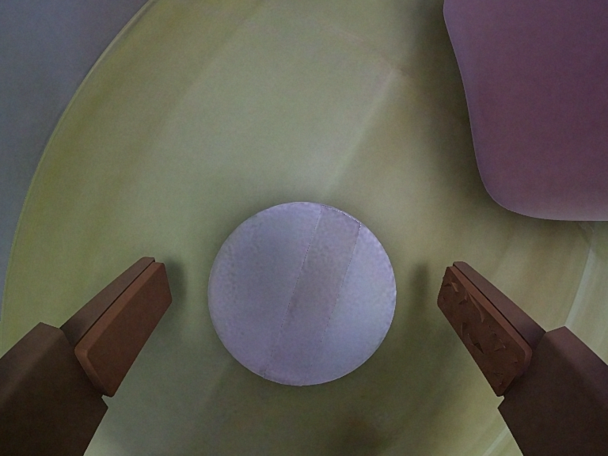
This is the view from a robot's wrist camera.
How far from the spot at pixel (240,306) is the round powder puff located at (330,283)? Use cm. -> 2.7 centimeters
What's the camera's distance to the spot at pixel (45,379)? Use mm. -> 23 millimeters
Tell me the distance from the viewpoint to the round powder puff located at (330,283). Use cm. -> 7.5 centimeters
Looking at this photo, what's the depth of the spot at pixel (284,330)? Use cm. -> 7.4 centimeters
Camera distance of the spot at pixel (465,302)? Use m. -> 0.055 meters
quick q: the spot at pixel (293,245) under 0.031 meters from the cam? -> Nope
